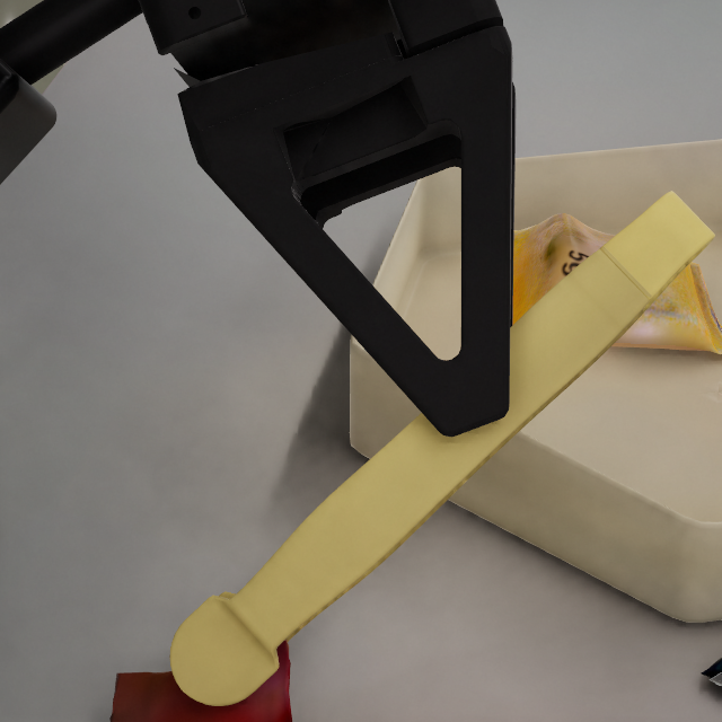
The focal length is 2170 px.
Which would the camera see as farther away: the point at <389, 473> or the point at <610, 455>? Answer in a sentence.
Given the point at <389, 473> and the point at <610, 455>, the farther one from the lens is the point at <610, 455>.
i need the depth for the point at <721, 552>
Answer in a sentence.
In this image, the depth of the point at <721, 552> is roughly 519 mm.
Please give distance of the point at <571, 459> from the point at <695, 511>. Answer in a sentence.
The direct distance between the point at <571, 459> and the point at <695, 511> works out to 55 mm.
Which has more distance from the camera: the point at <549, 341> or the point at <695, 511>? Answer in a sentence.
Comparing how far the point at <695, 511> and the point at <549, 341> are from the camera, the farther is the point at <695, 511>.
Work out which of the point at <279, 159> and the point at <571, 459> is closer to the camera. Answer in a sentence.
Between the point at <279, 159> and the point at <571, 459>, the one more in the foreground is the point at <279, 159>.
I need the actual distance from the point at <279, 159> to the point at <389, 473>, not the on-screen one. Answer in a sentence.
distance from the point at <279, 159> to the point at <389, 473> is roughly 69 mm
